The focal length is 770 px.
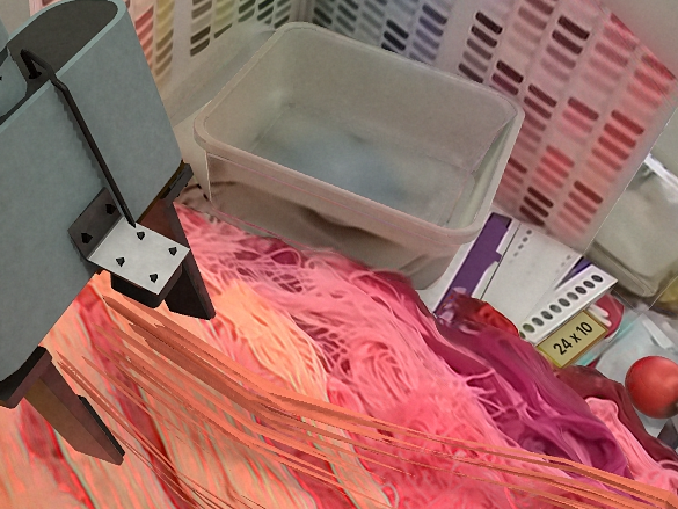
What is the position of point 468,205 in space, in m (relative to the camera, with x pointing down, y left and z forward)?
(-0.047, -0.125, 0.745)

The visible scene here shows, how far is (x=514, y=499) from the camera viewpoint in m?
0.498

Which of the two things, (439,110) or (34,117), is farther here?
(439,110)

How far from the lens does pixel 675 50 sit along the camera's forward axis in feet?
1.964

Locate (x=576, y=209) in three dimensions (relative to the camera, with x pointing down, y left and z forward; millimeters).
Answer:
(-44, -232, 756)

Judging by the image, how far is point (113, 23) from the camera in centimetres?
32.1

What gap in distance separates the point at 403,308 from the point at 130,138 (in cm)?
33.8

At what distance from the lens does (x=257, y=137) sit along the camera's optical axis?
30.24 inches

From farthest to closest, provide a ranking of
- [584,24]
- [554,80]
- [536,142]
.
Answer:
1. [536,142]
2. [554,80]
3. [584,24]

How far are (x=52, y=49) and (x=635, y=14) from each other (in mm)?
469

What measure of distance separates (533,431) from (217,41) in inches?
20.25

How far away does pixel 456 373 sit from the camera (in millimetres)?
581

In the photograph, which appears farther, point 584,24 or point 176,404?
point 584,24

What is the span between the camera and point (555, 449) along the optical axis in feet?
1.803

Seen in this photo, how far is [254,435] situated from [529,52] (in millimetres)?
428

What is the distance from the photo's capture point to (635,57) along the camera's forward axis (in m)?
0.627

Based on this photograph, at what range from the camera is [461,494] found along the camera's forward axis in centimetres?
48.3
